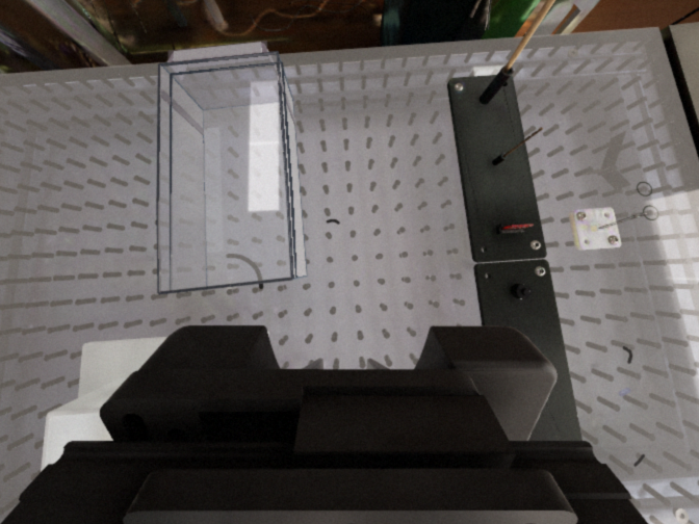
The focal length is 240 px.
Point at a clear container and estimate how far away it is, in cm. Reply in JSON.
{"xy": [219, 119], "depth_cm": 26.0}
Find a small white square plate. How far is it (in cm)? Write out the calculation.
Location: (591, 220)
Edge pixels: (572, 230), (617, 227)
Apparent span = sqrt((617 - 572)^2 + (230 - 227)^2) = 45 px
Physical span ≈ 4.2 cm
Distance = focal length * physical span / apparent span = 240 * 4.2 / 45 = 22.4 cm
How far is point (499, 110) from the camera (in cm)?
25.4
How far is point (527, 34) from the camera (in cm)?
18.7
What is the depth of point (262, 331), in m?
0.050
